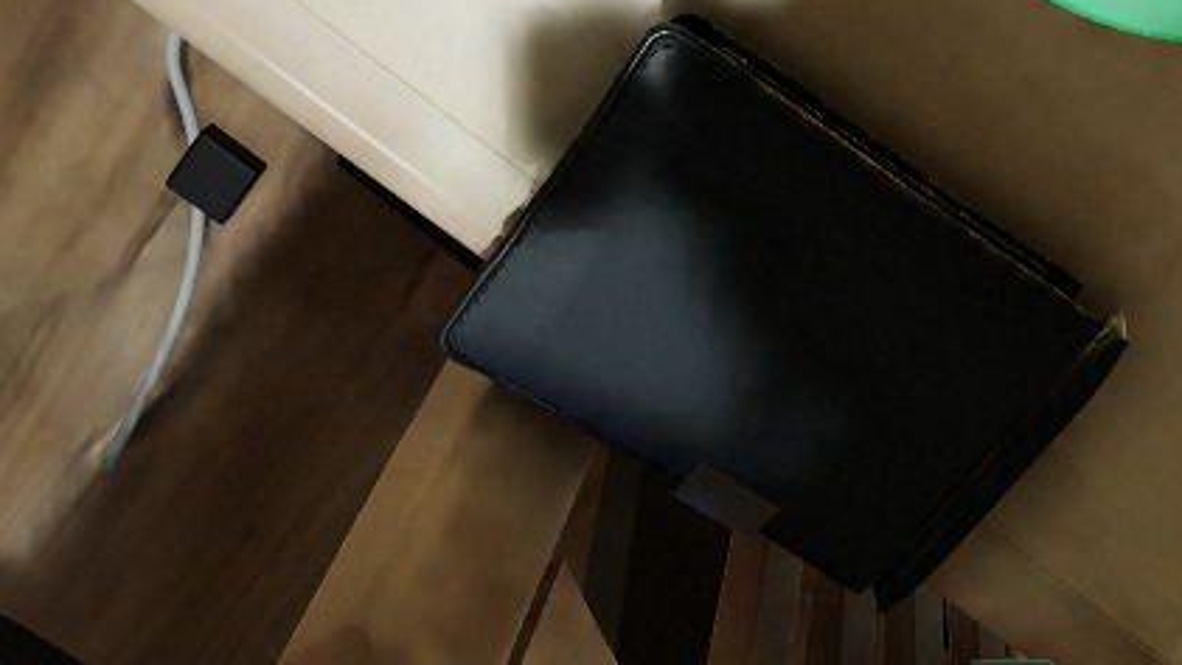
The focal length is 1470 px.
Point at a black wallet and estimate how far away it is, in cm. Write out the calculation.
Location: (734, 360)
Endpoints: (553, 170), (1007, 487)
Span in pixels = √((1007 − 553)² + (487 − 170)²) = 554 px
Physical span ≈ 11.5 cm
Distance = focal length × physical span ÷ span in pixels = 1470 × 11.5 ÷ 554 = 30.5 cm
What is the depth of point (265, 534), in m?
1.242
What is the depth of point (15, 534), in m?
1.242
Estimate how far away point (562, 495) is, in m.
0.299
